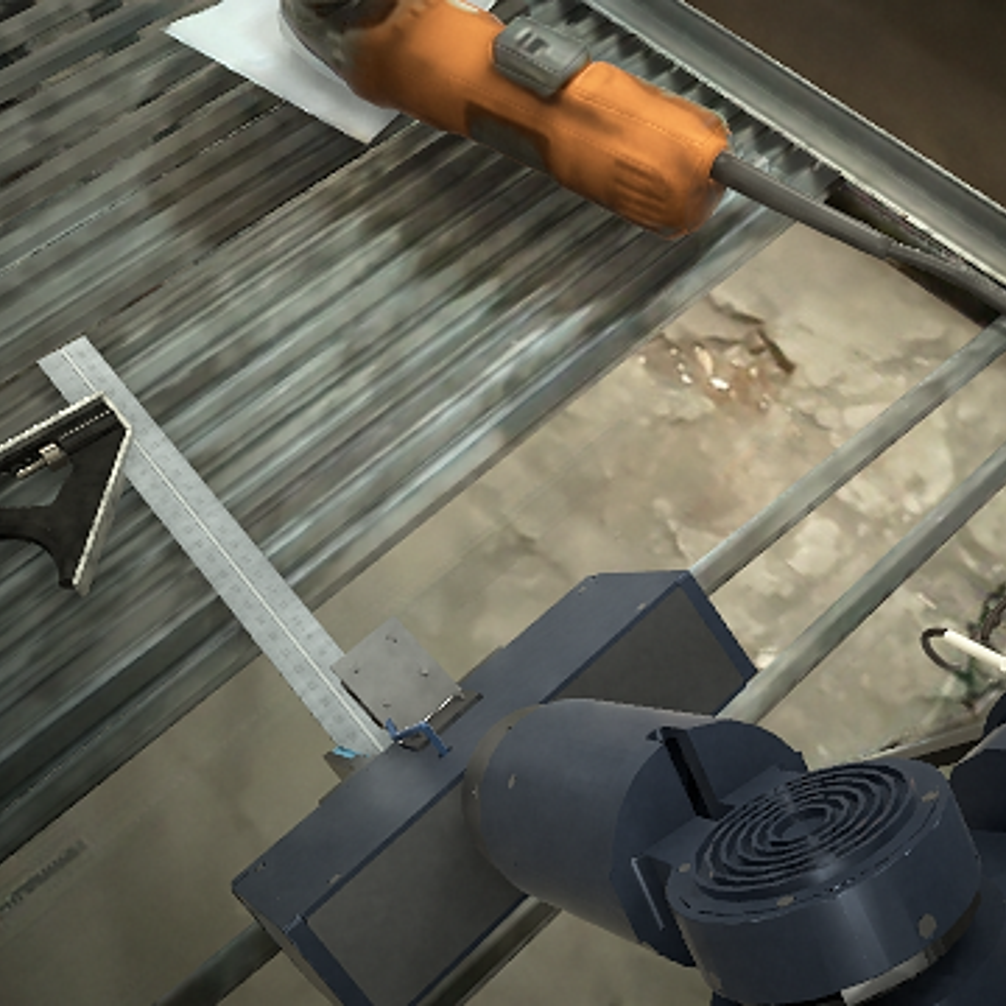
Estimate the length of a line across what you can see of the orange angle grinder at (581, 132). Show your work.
Real size ~ 6.6 cm
Edge pixels: (558, 184), (613, 64)
Size in the image = sqrt((613 - 558)**2 + (184 - 64)**2) = 132 px
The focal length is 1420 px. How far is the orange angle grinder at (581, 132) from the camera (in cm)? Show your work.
Depth = focal length * real size / size in the image = 1420 * 6.6 / 132 = 71.0 cm
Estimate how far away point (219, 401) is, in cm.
67.8
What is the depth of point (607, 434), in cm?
176.1
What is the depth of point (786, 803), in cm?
30.6
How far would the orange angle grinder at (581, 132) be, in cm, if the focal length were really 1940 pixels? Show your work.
Depth = focal length * real size / size in the image = 1940 * 6.6 / 132 = 97.0 cm
